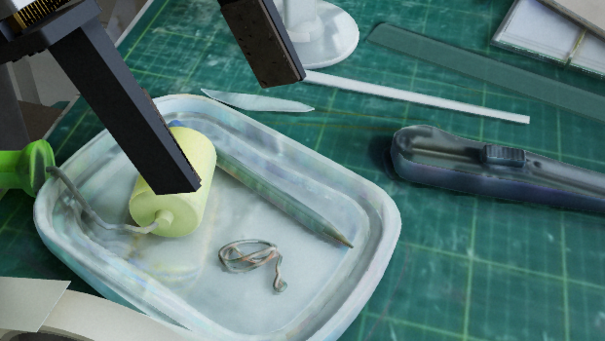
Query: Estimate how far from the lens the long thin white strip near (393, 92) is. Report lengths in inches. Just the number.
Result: 18.1
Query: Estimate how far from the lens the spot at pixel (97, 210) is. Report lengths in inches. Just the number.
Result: 14.6
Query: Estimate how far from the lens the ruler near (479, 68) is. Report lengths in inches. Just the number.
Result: 19.0
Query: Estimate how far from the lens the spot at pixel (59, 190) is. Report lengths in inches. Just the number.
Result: 14.7
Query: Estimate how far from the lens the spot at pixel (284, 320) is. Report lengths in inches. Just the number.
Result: 13.0
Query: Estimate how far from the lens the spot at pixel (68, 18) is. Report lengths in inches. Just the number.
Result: 8.8
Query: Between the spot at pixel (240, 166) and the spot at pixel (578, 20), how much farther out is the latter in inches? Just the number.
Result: 5.1
